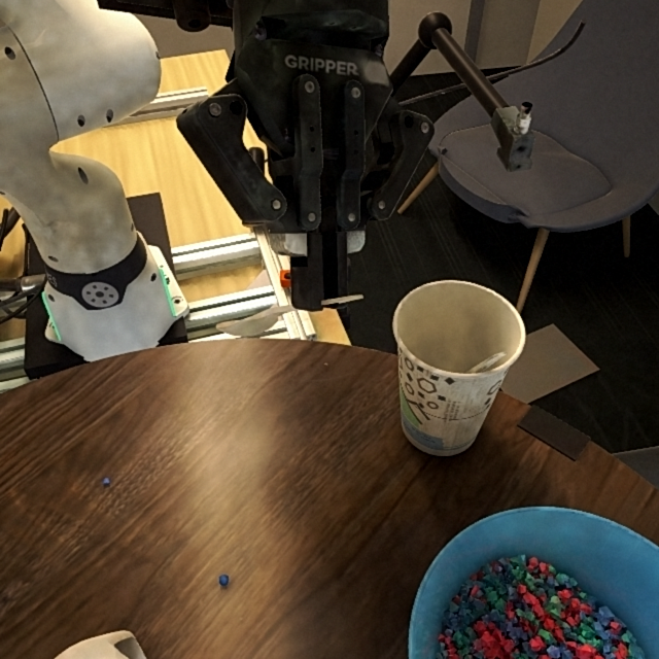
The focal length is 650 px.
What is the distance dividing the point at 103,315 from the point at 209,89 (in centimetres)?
81.8

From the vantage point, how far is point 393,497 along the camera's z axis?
473 mm

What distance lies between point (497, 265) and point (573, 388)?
21.42 inches

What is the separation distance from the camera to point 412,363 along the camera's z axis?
425 mm

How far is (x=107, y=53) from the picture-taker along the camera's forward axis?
605 millimetres

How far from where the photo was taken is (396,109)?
1.086 feet

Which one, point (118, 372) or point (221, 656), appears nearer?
point (221, 656)

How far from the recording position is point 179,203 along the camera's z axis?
1.139 meters

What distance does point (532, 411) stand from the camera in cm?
52.3

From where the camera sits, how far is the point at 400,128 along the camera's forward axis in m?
0.324

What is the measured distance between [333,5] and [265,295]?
676 mm

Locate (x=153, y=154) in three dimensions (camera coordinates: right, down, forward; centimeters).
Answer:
(-33.7, -33.5, 124.5)

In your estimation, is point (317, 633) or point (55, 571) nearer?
point (317, 633)

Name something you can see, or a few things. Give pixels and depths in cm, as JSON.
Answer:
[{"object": "blue bowl", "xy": [594, 556], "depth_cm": 39.8}, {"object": "paper cup", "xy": [445, 332], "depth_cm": 49.3}]

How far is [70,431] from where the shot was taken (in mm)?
515

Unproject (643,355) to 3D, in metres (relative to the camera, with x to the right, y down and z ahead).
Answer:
(0.928, 0.078, 1.920)

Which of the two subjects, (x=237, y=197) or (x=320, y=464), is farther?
(x=320, y=464)

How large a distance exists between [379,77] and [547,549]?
11.64 inches
